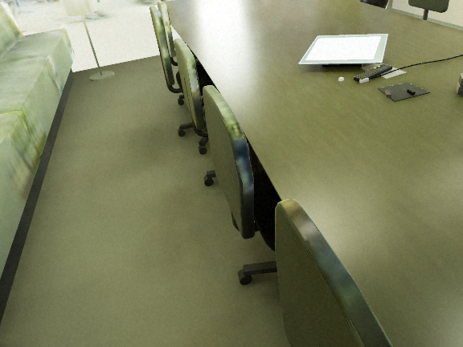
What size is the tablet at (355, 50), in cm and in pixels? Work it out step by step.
Physical size ≈ 31.0 cm
Edges: (306, 52), (384, 49)
Size in pixels = sqrt((384 - 306)^2 + (52 - 49)^2) = 78 px
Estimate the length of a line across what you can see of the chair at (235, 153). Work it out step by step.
Physical size ≈ 53.9 cm
Edges: (212, 86), (269, 247)
Size in pixels = sqrt((269 - 212)^2 + (247 - 86)^2) = 171 px
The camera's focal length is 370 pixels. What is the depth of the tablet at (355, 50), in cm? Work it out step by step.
Distance from the camera = focal length * physical size / size in pixels = 370 * 31.0 / 78 = 147.1 cm
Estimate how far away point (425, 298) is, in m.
0.63
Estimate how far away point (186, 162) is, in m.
2.47
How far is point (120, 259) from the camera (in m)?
1.81
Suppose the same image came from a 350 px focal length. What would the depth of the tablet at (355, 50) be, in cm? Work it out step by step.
Distance from the camera = focal length * physical size / size in pixels = 350 * 31.0 / 78 = 139.1 cm
